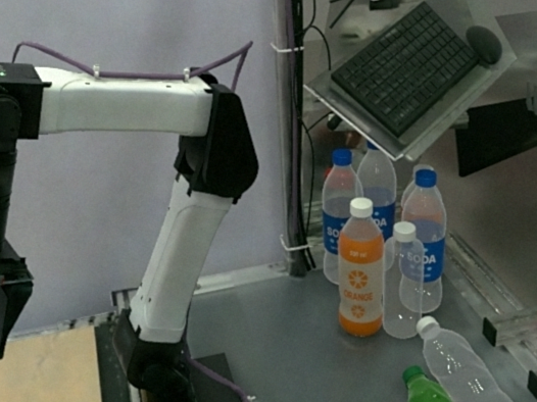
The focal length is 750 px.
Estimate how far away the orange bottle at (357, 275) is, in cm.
106.4
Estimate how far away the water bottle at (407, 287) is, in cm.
103.1
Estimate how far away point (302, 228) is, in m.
1.205
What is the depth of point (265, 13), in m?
1.115
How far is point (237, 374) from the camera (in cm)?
104.1
